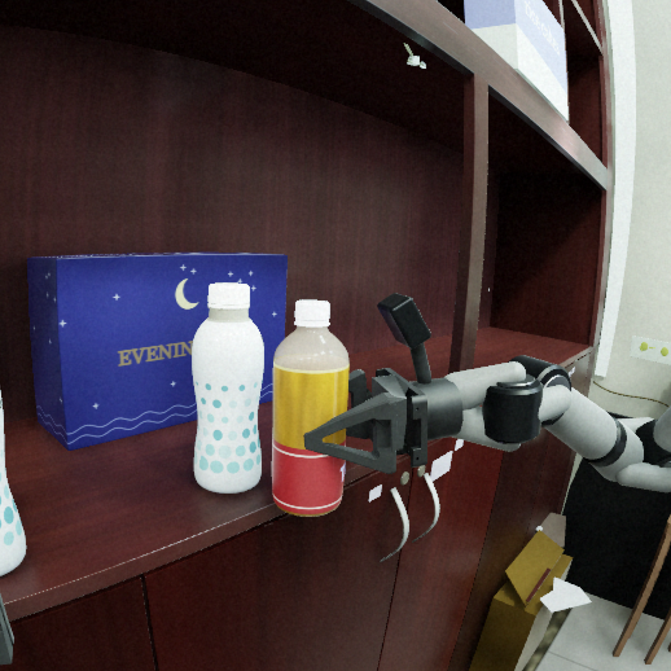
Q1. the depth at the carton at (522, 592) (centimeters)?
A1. 114.1 centimeters.

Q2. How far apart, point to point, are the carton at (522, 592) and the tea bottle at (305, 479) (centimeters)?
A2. roughly 104.4 centimeters

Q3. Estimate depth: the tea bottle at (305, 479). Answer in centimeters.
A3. That's 41.6 centimeters.

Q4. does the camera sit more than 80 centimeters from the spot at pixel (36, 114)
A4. Nope

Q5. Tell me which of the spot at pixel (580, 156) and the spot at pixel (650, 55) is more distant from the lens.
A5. The spot at pixel (650, 55).

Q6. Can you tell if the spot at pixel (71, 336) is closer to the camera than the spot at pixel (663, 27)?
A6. Yep

